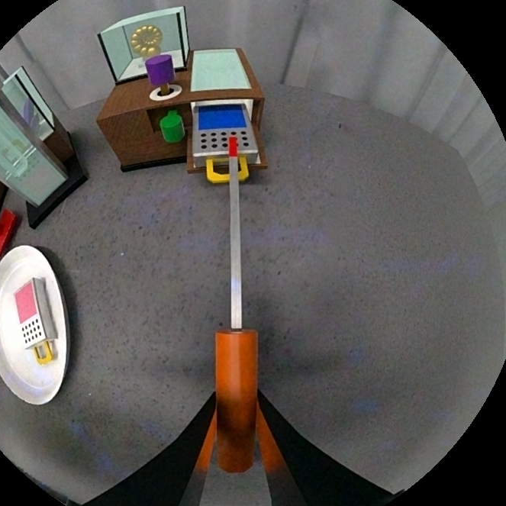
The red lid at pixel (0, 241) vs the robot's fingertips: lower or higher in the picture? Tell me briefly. The red lid at pixel (0, 241) is higher in the picture.
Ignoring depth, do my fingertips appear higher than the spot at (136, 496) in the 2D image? Yes.
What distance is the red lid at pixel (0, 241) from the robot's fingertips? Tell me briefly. Measured at the fingertips, my distance to the red lid at pixel (0, 241) is 0.349 m.
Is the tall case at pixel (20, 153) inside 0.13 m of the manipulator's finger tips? No
